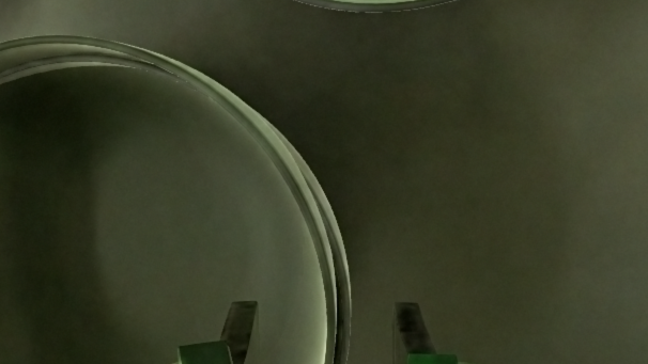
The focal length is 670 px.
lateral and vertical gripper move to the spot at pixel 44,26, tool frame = left: 12.1 centimeters and up: 7.9 centimeters
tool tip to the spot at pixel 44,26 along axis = 12.5 centimeters
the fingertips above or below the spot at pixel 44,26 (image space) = below
